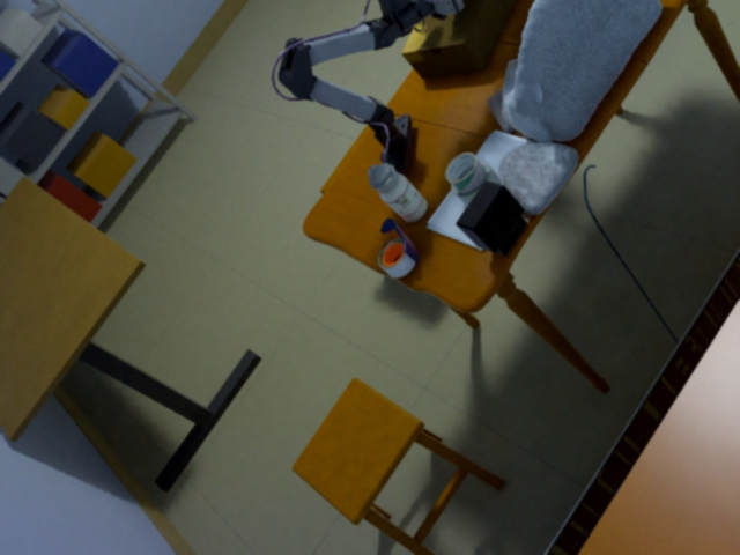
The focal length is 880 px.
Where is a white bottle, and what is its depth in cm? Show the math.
Location: (409, 197)
Edges: (395, 210), (414, 188)
Apparent span = √((414 − 395)² + (210 − 188)²) = 29 px
Physical span ≈ 7.4 cm
Distance from the camera = focal length × physical span / apparent span = 880 × 7.4 / 29 = 224.6 cm
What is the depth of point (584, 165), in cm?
306.6
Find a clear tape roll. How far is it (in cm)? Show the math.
Location: (480, 172)
Edges: (452, 185), (478, 159)
Apparent span = √((478 − 452)² + (185 − 159)²) = 37 px
Physical span ≈ 8.8 cm
Distance from the camera = focal length × physical span / apparent span = 880 × 8.8 / 37 = 209.3 cm
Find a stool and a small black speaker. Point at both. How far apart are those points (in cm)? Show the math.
Stool: pixel (348, 436), depth ≈ 244.7 cm
Small black speaker: pixel (497, 231), depth ≈ 196.9 cm
Difference across the image ≈ 64.3 cm
Depth difference = 244.7 − 196.9 = 47.8 cm
Total distance = √(difference across the image² + depth difference²) = √(64.3² + 47.8²) = 80.1 cm
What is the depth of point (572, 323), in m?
2.750
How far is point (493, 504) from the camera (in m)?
2.586
